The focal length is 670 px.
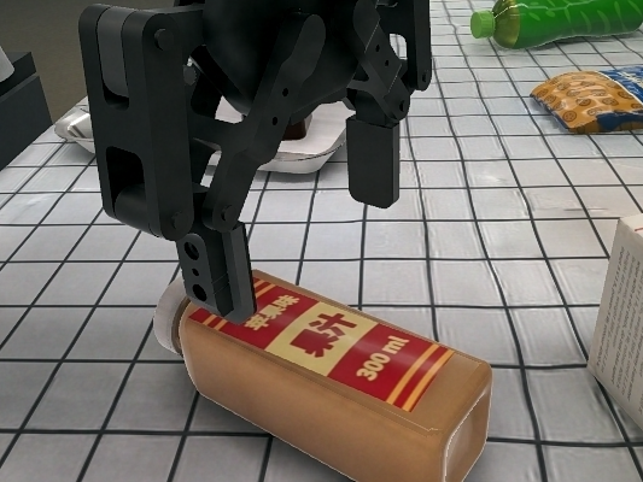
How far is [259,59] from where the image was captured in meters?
0.192

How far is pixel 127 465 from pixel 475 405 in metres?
0.149

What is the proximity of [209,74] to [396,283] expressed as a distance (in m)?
0.219

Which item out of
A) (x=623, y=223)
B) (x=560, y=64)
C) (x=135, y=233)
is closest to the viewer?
(x=623, y=223)

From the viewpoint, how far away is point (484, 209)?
46.0cm

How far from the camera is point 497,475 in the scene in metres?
0.271

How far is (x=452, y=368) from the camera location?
25.6 centimetres

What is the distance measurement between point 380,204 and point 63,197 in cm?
31.5

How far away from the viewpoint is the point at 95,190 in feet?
1.693

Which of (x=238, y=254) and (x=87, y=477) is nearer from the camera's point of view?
(x=238, y=254)

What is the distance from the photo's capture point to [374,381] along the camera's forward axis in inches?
9.90

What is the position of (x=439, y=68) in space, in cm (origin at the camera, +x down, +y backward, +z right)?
(-19.1, -73.1, 13.0)

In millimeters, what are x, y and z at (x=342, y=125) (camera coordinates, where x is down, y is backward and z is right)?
(-103, -594, 18)

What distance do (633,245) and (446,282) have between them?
13.3 cm

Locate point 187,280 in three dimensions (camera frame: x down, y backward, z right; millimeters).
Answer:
(13, -217, -43)

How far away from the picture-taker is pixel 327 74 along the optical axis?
220 millimetres

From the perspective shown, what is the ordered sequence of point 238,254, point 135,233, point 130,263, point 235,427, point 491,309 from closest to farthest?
point 238,254 < point 235,427 < point 491,309 < point 130,263 < point 135,233

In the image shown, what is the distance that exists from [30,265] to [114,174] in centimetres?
28.0

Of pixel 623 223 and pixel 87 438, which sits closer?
pixel 623 223

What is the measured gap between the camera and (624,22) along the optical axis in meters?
0.782

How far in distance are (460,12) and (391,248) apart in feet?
2.088

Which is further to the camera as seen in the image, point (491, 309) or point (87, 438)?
point (491, 309)

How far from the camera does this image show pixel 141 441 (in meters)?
0.299
